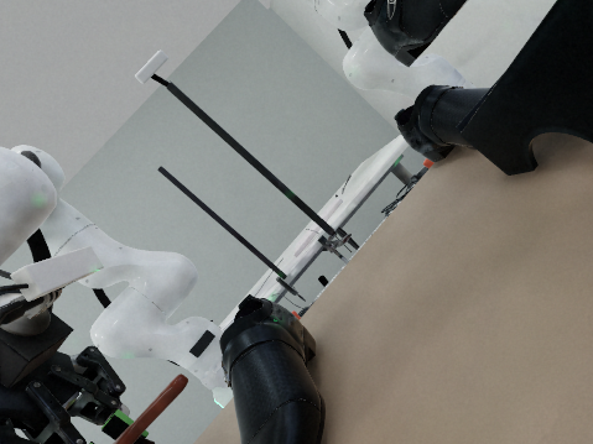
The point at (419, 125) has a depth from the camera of 0.596 meters.
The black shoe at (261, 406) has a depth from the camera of 0.311 meters.
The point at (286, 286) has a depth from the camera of 1.239 meters.
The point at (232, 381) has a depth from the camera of 0.363 meters.
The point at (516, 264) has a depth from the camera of 0.264 meters.
